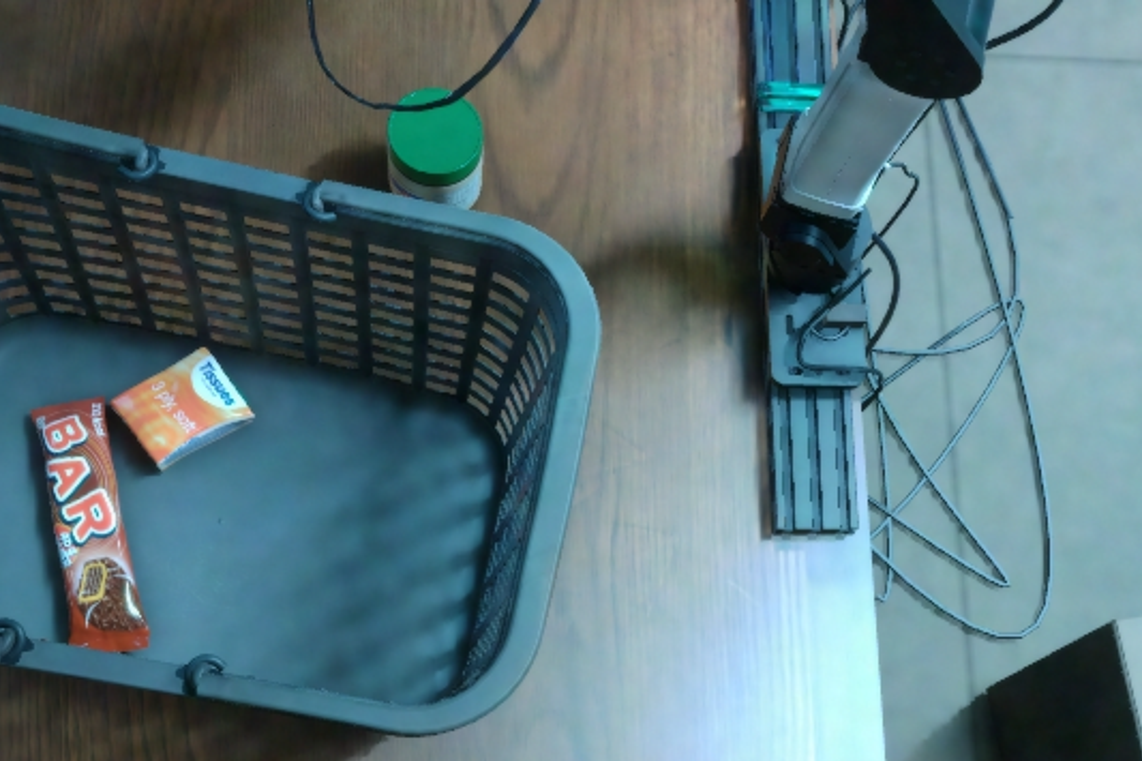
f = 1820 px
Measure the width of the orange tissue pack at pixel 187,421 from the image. 0.07 metres
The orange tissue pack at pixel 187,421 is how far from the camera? 1.20 metres
